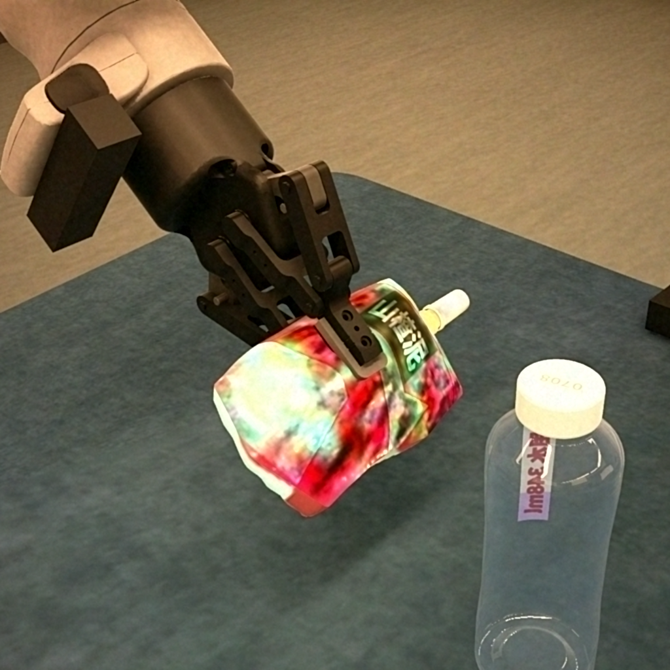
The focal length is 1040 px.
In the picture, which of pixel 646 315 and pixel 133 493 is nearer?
pixel 133 493

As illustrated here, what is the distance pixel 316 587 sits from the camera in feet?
1.872

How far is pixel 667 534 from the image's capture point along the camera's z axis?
1.954 feet

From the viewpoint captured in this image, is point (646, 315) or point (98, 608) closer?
point (98, 608)

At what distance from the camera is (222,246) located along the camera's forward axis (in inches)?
21.36

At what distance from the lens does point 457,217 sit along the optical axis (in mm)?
944

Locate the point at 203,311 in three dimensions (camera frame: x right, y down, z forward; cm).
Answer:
(-7.4, -1.3, 58.5)

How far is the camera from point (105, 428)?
2.292 ft

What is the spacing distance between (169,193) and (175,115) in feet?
0.127

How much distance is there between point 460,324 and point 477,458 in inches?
6.23

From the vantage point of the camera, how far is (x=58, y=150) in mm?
494

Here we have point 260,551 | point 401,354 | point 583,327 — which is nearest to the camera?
point 401,354

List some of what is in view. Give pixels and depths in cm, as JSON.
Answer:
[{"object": "clear water bottle", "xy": [535, 608], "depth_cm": 46.6}, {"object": "spouted pouch", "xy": [319, 407], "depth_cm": 50.6}]

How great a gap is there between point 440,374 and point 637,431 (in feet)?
0.617

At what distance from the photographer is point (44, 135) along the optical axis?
488 mm

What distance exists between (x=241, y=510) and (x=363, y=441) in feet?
0.480

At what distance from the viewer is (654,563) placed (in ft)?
1.892

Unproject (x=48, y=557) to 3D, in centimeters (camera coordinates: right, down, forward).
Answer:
(-16.5, 12.8, 59.8)
